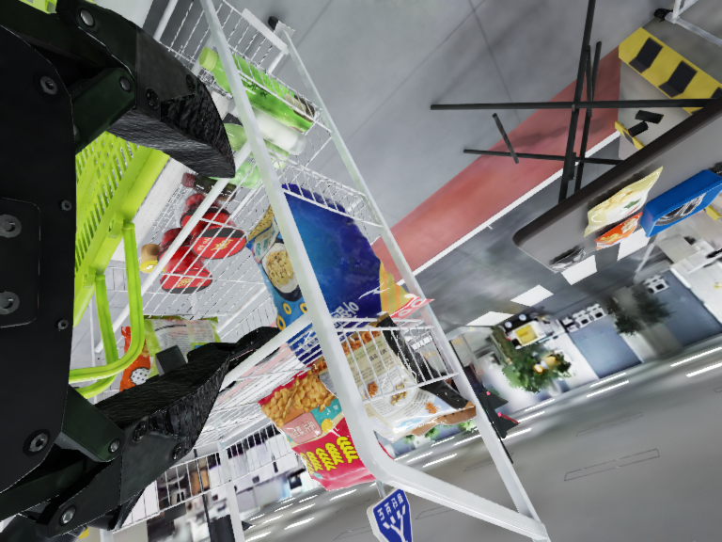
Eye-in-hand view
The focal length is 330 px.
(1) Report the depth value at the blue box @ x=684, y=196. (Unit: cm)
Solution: 108.6 cm.
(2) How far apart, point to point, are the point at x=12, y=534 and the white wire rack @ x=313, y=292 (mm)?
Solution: 435 mm.
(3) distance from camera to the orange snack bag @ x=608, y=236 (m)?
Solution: 1.225 m.
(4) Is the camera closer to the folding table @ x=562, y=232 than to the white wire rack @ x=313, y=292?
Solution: No.
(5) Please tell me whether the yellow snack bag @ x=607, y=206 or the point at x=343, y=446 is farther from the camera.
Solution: The yellow snack bag @ x=607, y=206.
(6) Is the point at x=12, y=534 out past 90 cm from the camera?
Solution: No.
